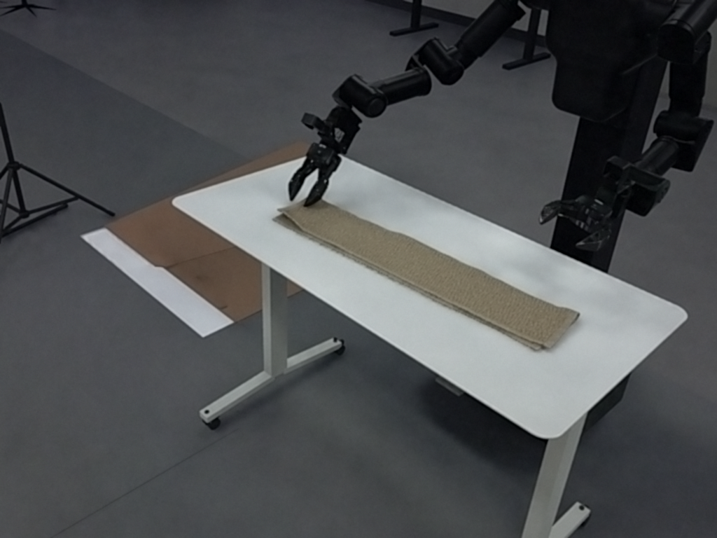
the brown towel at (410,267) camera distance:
1.62m
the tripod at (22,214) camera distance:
3.13m
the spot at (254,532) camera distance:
1.92m
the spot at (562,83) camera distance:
1.85m
